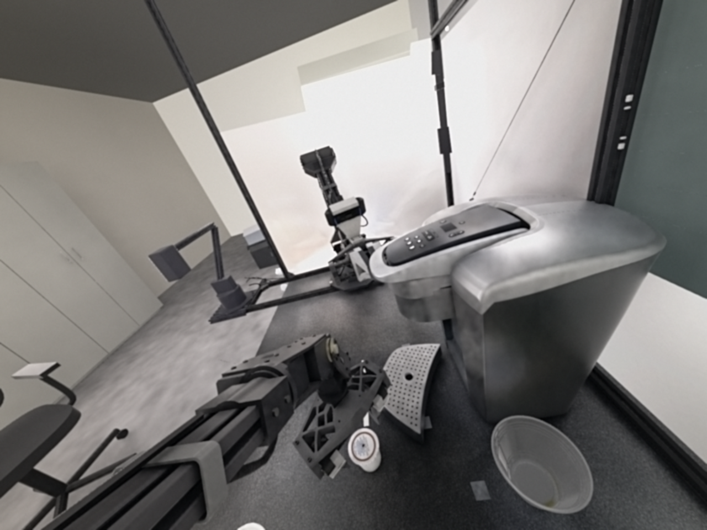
Question: Width across the white coffee capsule, please.
Answer: 50 mm wide.

Question: Compute the norm of the vector from the white coffee capsule at pixel <361, 454> to the translucent plastic cup at pixel <524, 457>.
Answer: Just about 241 mm.

Question: Depth of the white coffee capsule from the viewer?
Answer: It's 371 mm away.

